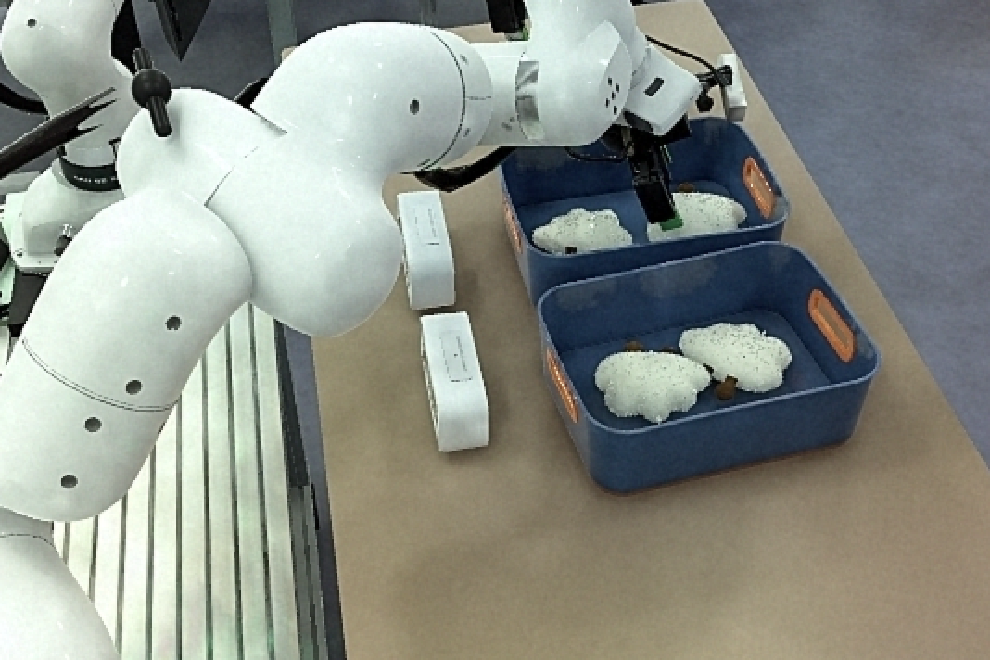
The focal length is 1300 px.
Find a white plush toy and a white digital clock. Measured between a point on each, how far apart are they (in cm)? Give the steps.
White plush toy: pixel (649, 392), depth: about 122.1 cm
White digital clock: pixel (432, 240), depth: about 137.5 cm
Gap in the image plane: about 24.4 cm
Depth gap = 137.5 - 122.1 = 15.4 cm
Distance = sqrt(gap in the image plane^2 + depth gap^2) = sqrt(24.4^2 + 15.4^2) = 28.9 cm
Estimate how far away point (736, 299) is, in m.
1.332
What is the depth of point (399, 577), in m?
1.141
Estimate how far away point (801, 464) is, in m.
1.203
